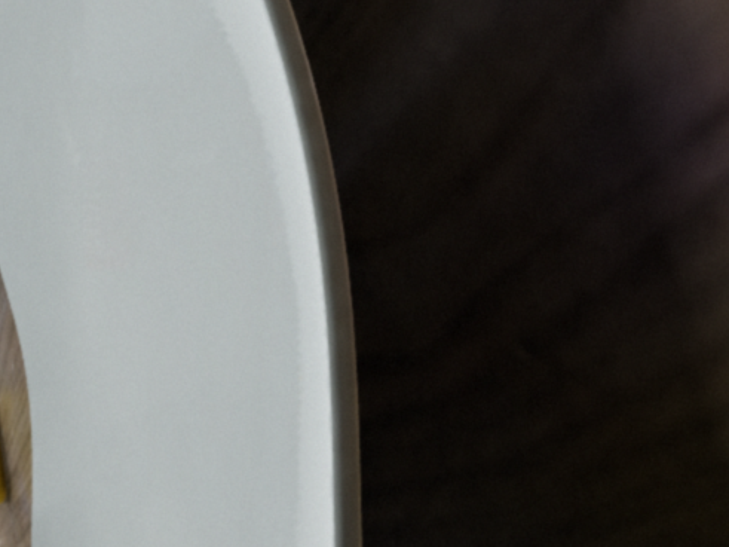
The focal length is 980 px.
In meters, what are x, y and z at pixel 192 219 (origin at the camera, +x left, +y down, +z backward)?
(0.029, -0.009, -0.163)

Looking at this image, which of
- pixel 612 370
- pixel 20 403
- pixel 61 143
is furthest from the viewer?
pixel 20 403

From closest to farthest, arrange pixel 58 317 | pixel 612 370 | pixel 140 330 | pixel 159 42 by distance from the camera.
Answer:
pixel 612 370 < pixel 159 42 < pixel 140 330 < pixel 58 317

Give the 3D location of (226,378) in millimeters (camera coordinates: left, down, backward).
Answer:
(22, 17, -157)

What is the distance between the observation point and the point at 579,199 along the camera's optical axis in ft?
0.396

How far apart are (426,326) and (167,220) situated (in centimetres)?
5.3

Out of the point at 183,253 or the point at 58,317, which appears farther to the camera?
the point at 58,317

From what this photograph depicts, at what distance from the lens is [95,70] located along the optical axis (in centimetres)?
20.9

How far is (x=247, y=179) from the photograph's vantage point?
0.451 ft

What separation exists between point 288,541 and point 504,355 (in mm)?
40

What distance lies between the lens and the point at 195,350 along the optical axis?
0.560 feet

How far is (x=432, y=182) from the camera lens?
146 mm

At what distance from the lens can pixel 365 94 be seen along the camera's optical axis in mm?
158

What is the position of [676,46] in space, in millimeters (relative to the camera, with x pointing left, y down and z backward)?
(-32, -24, -105)

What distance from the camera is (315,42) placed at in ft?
0.555

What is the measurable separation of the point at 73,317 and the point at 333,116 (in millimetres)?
121

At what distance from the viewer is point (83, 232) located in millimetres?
238

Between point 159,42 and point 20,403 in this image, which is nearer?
point 159,42

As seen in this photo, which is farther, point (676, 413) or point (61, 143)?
point (61, 143)

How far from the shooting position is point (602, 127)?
4.55 inches

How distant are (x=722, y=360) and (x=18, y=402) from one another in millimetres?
460

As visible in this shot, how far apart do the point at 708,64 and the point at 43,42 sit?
6.96 inches

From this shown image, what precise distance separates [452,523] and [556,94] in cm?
7.3
